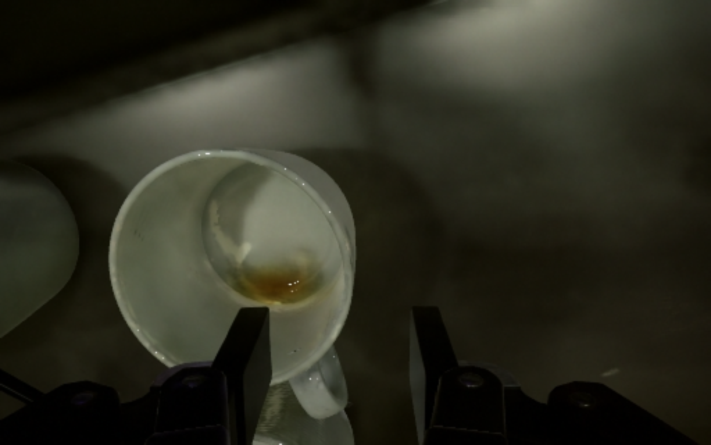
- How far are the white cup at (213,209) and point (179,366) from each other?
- About 0.149 metres.
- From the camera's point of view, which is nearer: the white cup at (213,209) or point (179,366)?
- Point (179,366).
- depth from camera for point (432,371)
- About 0.115 metres.
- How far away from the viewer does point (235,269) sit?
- About 0.271 metres.
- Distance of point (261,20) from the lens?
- About 0.243 metres.
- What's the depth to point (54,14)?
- About 0.190 metres.
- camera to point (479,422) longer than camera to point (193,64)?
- Nope.
